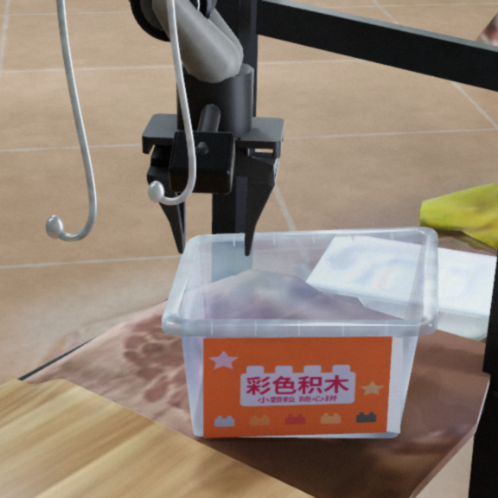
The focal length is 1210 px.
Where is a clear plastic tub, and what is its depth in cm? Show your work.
Position in the image: (273, 347)
Endpoints: (165, 332), (434, 332)
Apparent size = 434 - 165 = 269 px
Physical size ≈ 19.9 cm
Depth = focal length * physical size / apparent size = 1210 * 19.9 / 269 = 89.5 cm
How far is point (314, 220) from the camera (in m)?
2.419
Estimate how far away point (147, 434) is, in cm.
92.2
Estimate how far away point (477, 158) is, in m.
2.754
